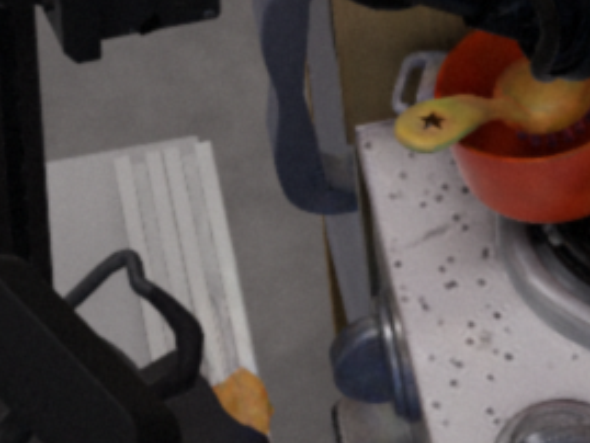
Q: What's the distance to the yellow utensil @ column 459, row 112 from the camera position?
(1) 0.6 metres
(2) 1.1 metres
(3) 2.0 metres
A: (3)
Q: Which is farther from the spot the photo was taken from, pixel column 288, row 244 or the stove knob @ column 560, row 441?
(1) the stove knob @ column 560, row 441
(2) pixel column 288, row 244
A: (2)
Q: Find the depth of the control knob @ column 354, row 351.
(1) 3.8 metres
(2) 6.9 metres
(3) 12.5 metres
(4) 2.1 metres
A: (4)
